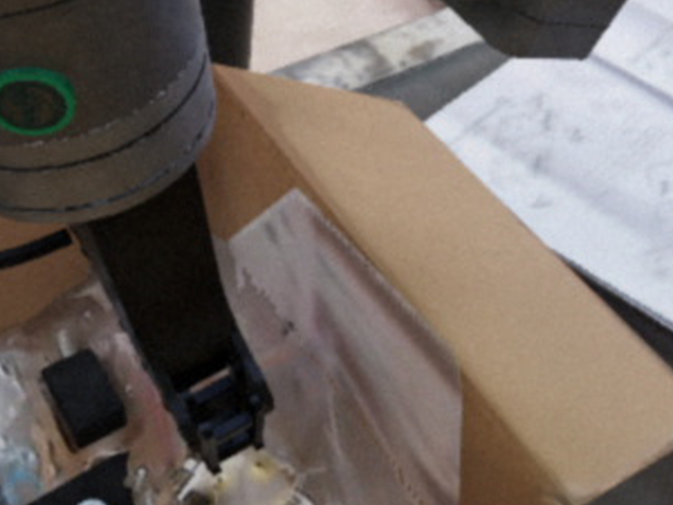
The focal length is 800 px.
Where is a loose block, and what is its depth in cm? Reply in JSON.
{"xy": [97, 409], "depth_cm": 35.2}
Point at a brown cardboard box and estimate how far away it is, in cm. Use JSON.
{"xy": [315, 205], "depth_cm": 31.5}
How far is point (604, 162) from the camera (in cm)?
54.6
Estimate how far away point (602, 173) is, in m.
0.538
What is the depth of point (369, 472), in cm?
34.5
